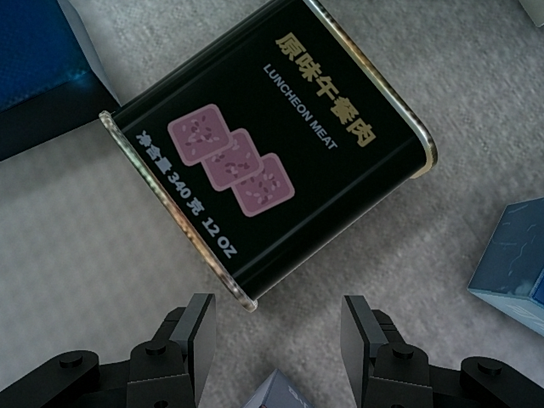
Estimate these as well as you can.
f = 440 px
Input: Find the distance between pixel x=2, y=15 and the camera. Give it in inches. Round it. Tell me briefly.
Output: The distance between the lens and pixel x=2, y=15 is 7 inches.
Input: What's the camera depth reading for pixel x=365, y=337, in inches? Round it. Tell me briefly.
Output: From the viewpoint of this photo, pixel x=365, y=337 is 5 inches away.
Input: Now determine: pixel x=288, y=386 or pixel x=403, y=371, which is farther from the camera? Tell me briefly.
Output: Out of pixel x=288, y=386 and pixel x=403, y=371, the one further from the camera is pixel x=288, y=386.
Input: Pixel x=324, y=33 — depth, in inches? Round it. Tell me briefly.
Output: Measured from the camera, pixel x=324, y=33 is 7 inches away.
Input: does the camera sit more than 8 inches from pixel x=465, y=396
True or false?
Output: False
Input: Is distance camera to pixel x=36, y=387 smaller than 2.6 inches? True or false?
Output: False
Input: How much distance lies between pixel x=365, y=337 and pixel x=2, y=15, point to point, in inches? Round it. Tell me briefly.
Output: Pixel x=365, y=337 and pixel x=2, y=15 are 7 inches apart.
